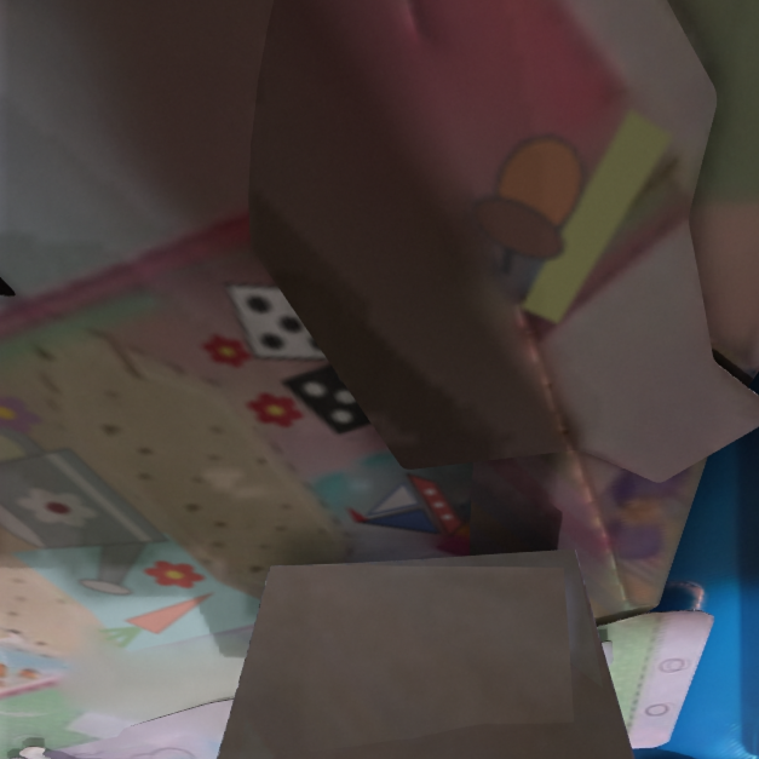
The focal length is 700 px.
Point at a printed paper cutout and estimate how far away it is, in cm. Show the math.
Pixel: (529, 213)
Edges: (249, 212), (689, 212)
Span in the image = 689 - 249 = 440 px
Physical span ≈ 4.7 cm
Distance from the camera = focal length · physical span / span in the image = 700 · 4.7 / 440 = 7.5 cm
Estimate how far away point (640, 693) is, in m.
0.160
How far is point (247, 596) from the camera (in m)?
0.130
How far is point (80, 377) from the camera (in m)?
0.091
